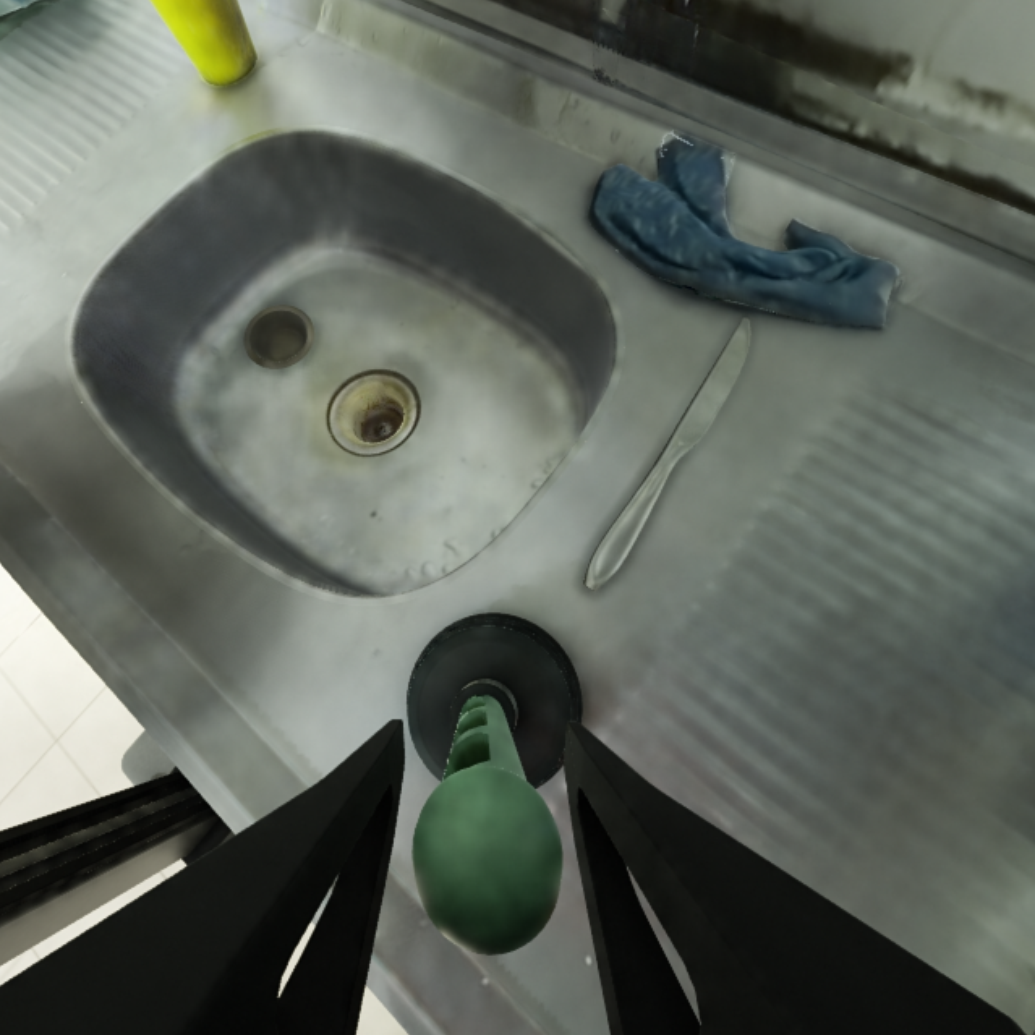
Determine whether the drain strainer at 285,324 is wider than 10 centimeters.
No.

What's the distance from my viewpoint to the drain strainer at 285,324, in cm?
42.6 centimeters, roughly.

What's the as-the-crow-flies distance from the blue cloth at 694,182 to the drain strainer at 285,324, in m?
That's roughly 0.368 meters.

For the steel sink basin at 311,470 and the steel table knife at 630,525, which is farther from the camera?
Farther: the steel sink basin

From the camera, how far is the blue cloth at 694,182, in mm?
That's 277 millimeters.

